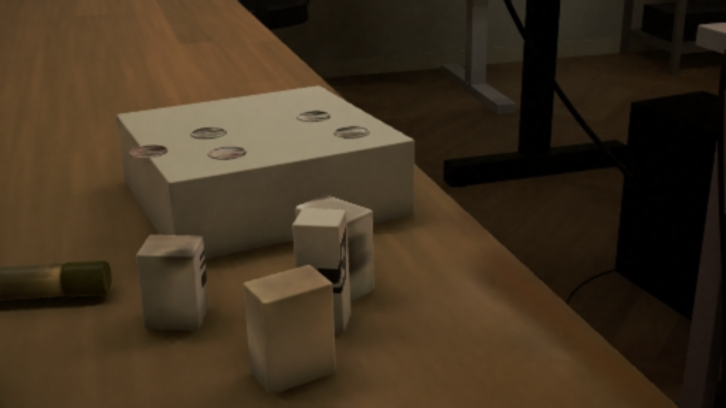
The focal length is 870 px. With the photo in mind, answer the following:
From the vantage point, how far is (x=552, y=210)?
230.8 centimetres

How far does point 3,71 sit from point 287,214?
1.981 ft

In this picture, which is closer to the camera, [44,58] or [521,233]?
[44,58]

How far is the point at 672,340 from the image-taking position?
170.2 centimetres

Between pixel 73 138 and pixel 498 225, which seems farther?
pixel 498 225

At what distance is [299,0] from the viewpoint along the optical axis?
2.614 metres

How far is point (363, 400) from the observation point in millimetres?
403

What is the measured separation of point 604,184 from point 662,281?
0.680 m

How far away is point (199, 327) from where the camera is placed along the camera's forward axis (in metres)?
0.464

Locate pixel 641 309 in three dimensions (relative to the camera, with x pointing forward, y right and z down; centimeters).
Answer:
(181.6, 58.3, 22.1)

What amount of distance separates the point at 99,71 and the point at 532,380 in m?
0.736

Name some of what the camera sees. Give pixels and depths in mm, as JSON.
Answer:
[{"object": "capped cylinder", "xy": [31, 275], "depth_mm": 489}, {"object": "white block", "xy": [305, 350], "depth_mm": 409}]

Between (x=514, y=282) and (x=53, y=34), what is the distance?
2.972 ft

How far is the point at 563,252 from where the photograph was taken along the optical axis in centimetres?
207.2

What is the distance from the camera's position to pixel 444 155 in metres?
2.732

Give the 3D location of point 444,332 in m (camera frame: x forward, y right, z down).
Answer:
(0.457, 0.043, 0.068)

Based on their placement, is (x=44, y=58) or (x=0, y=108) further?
(x=44, y=58)

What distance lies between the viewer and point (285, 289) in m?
0.400
